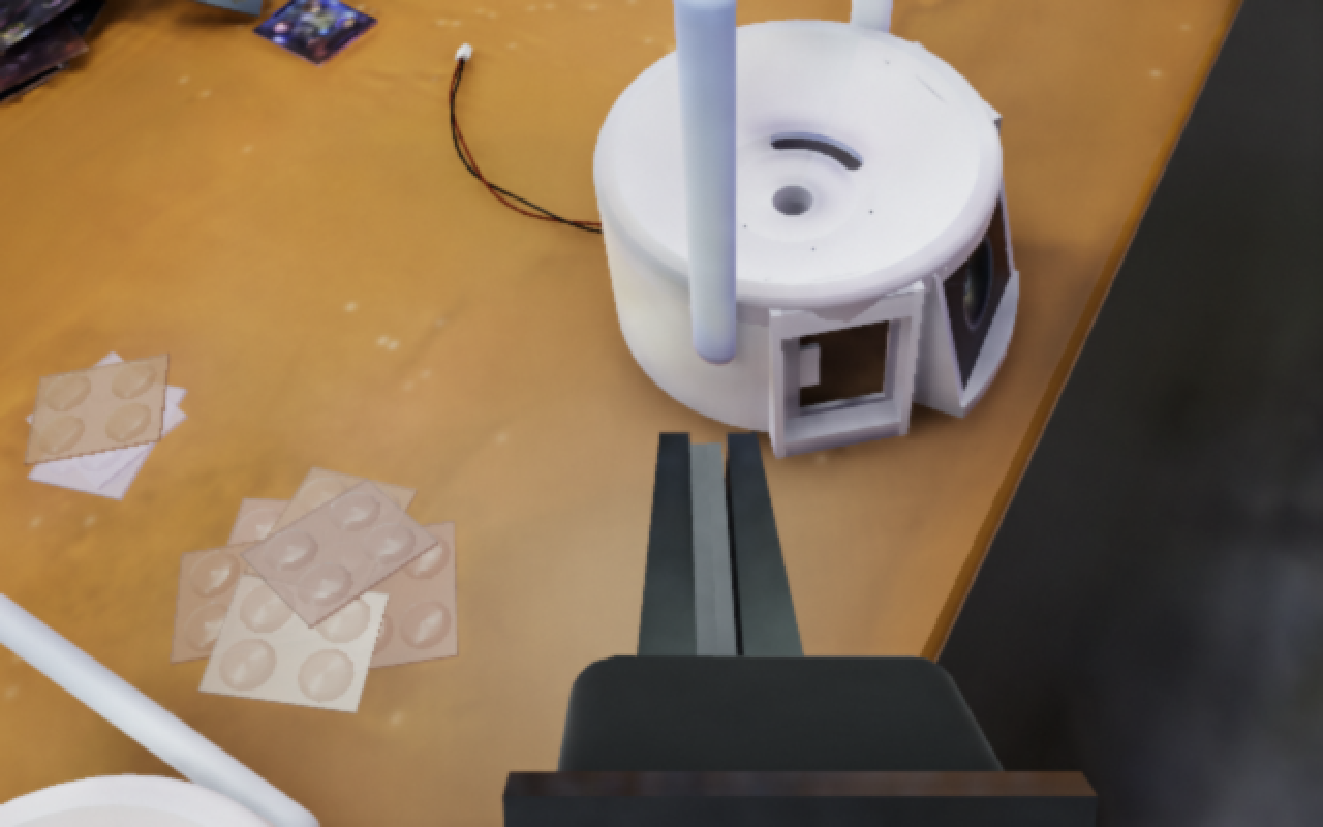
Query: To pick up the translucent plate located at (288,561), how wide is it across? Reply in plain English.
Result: Around 3.5 cm across.
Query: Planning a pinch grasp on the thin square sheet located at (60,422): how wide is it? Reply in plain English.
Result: Looks like 3.6 cm.
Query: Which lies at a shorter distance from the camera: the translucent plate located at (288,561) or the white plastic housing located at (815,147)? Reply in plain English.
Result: The translucent plate is the nearer one.
